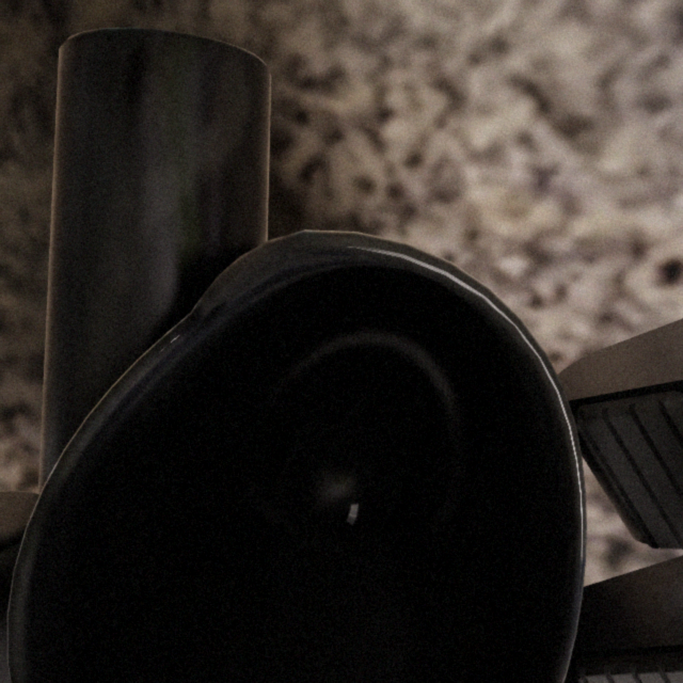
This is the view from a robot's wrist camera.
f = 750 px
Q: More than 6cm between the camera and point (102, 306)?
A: yes
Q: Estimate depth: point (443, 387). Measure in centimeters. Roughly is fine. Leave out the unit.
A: 14
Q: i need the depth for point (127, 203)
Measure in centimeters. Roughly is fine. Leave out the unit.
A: 11
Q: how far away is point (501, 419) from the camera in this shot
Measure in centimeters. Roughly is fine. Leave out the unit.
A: 14
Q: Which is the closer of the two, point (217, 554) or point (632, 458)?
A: point (632, 458)
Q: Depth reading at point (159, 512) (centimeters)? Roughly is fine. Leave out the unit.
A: 13
